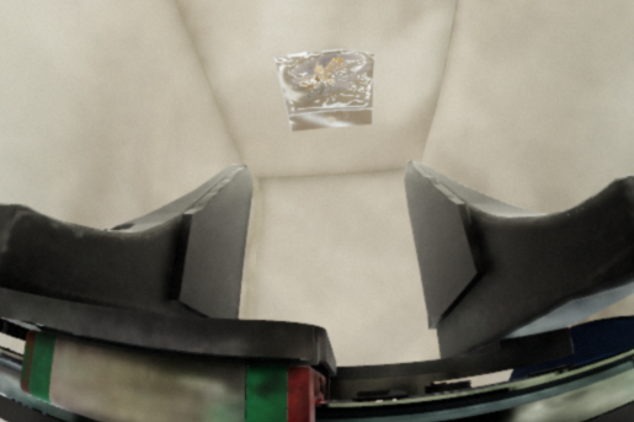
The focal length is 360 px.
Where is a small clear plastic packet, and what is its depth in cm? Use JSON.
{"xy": [315, 80], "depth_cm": 19.7}
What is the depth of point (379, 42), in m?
0.187
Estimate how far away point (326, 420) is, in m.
0.028
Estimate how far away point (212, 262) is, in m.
0.099
